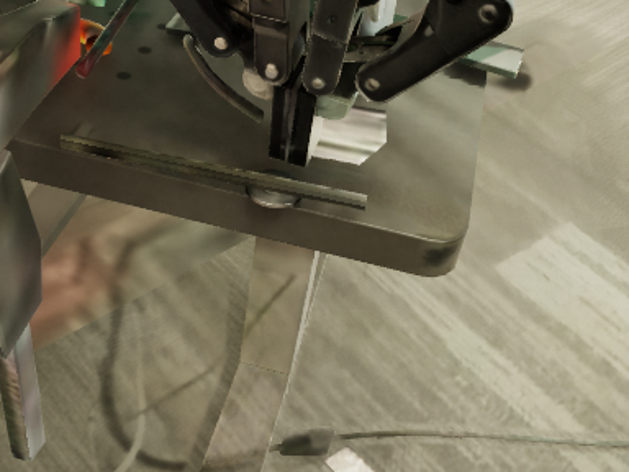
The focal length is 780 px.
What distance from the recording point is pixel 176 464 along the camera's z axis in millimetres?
1036

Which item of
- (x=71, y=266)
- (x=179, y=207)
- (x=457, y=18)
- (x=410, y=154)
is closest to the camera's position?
(x=457, y=18)

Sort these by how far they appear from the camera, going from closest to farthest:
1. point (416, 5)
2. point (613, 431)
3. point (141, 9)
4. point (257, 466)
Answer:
point (141, 9), point (416, 5), point (257, 466), point (613, 431)

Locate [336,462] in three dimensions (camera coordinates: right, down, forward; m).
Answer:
(0.030, 0.311, 1.070)

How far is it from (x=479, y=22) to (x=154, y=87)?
16.7 centimetres

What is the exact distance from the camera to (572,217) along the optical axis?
1554 mm

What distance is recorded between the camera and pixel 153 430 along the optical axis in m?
1.068

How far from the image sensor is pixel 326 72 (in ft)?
0.850

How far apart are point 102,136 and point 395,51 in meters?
0.132

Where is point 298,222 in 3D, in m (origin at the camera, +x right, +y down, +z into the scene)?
(-0.006, -0.005, 0.305)

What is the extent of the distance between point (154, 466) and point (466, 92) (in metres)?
0.797

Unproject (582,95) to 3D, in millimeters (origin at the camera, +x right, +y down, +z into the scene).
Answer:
(669, -350, 1923)

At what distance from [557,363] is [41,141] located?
1106 mm

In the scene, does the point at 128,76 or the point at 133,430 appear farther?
the point at 133,430

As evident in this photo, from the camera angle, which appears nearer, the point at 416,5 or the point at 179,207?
the point at 179,207

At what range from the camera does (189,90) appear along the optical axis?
34.9 cm

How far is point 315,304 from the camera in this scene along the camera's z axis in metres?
1.280

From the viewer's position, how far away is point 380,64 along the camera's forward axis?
0.250 meters

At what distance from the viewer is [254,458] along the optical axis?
0.946m

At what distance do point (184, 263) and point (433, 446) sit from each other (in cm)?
50.2

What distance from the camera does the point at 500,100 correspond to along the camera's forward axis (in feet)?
6.053

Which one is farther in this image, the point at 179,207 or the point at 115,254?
the point at 115,254

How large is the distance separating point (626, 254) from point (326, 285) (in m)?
0.613
